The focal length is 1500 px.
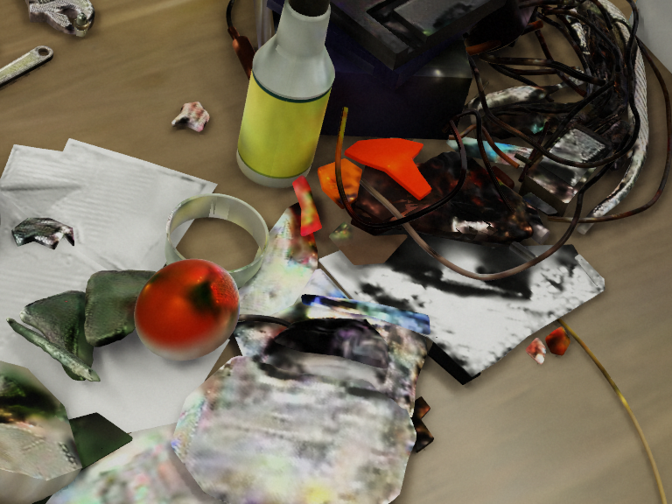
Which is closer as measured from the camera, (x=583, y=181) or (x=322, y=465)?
(x=322, y=465)

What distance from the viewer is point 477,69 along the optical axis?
1400mm

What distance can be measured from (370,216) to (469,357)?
6.09 inches

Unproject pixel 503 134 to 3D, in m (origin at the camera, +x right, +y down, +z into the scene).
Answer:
(0.156, -0.109, 1.390)

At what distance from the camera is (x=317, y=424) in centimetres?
114.9

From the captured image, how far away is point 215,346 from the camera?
1.157m

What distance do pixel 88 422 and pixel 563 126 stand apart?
20.66 inches

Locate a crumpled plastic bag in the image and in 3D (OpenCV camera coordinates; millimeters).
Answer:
(283, 407), at (-41, 120, 1155)

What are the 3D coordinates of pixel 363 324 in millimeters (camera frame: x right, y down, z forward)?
(22, 58, 1209)

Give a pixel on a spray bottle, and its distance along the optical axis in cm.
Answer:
(294, 100), 123.0 cm

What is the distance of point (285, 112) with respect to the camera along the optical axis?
1.241 meters

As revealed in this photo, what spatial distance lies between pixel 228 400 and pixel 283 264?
0.150m

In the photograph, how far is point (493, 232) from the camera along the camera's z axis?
50.85 inches

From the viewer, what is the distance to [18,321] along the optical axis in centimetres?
117.8

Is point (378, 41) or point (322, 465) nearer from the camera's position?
point (322, 465)

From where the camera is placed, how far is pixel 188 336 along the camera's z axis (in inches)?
44.67

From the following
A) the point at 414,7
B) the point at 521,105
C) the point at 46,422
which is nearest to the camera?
the point at 46,422

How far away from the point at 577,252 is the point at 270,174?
0.913ft

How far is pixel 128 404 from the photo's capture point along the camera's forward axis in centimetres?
114.5
